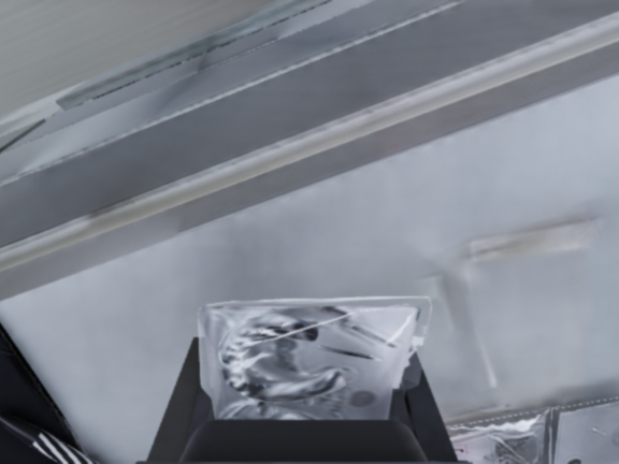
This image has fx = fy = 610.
Need the farther of pixel (425, 148) and pixel (90, 1) from the camera. Answer in JSON.
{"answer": "pixel (90, 1)"}

Could you work out the distance between pixel (340, 256) and pixel (126, 260)? Use millimeters. Answer in JSON.
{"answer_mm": 74}

does pixel (216, 261) exceed 90 mm in distance from the camera
Answer in JSON.
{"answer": true}

I'd like the distance from the camera to pixel (566, 304). Use millimeters. Answer in JSON.
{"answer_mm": 222}

i need the depth for pixel (340, 256)
Use millimeters. Answer in JSON.
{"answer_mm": 213}

What's the camera's distance to pixel (88, 26)? Use millimeters. Answer in JSON.
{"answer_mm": 1249}

What's the length of the vector from pixel (566, 304) to pixel (216, 261)? Use millimeters. Answer in JSON.
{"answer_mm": 127}

